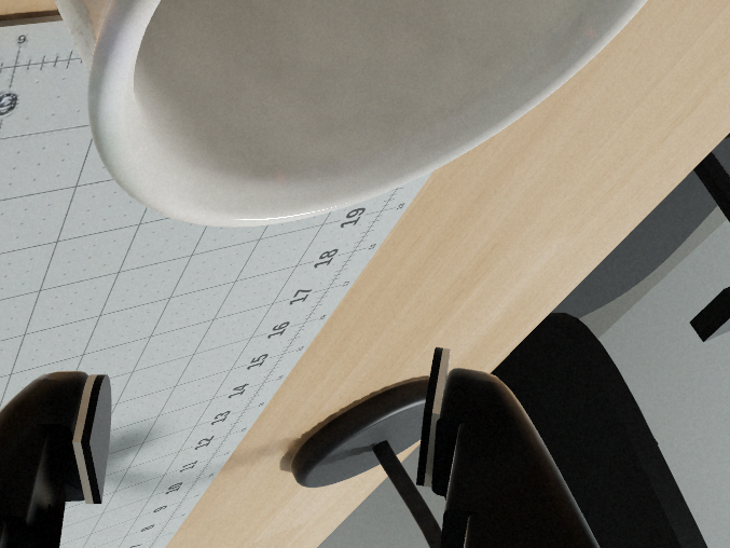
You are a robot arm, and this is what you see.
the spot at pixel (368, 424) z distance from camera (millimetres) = 611
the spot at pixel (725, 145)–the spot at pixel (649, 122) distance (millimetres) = 1014
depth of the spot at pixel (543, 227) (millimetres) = 522
